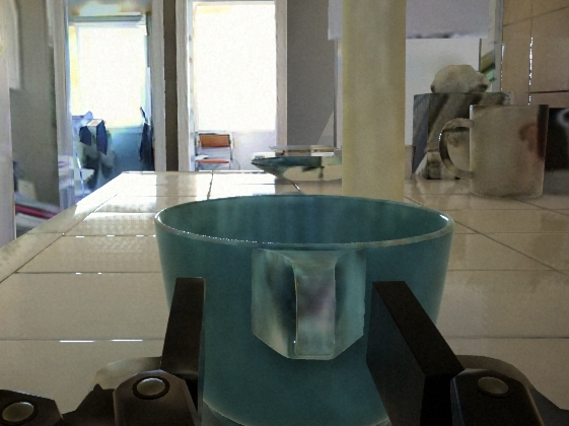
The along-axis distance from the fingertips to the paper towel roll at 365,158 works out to 16.4 inches.
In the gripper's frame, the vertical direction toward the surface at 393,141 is down.
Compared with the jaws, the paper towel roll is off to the right.
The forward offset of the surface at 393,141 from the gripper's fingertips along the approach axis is 16.4 inches.
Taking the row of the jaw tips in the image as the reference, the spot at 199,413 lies below it.
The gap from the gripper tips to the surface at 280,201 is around 4.5 inches.
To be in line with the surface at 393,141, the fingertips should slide 5.7 inches right.
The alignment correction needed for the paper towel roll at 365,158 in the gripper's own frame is 4.8 inches right and 2.7 inches down.
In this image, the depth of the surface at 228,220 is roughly 9.7 inches.
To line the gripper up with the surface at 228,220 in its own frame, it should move 0.4 inches left and 0.6 inches down.
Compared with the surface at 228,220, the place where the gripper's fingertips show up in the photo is lower.
